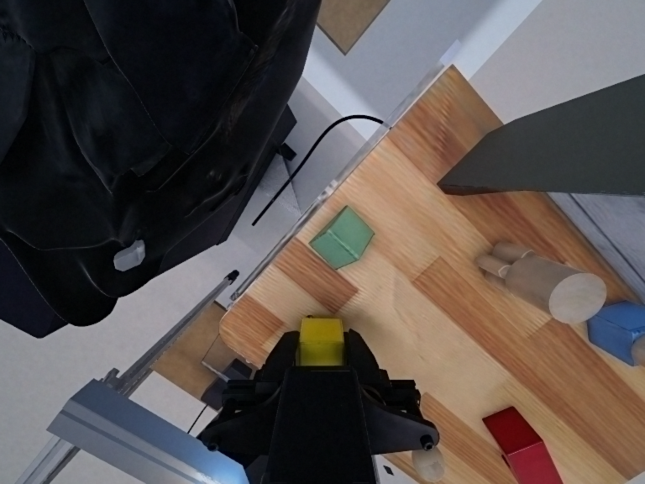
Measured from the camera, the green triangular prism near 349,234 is 15.6 centimetres away.
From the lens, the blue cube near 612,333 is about 16.8 centimetres away.
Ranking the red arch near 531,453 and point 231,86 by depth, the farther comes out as the red arch near 531,453.
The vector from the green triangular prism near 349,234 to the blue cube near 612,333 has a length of 20.4 centimetres.
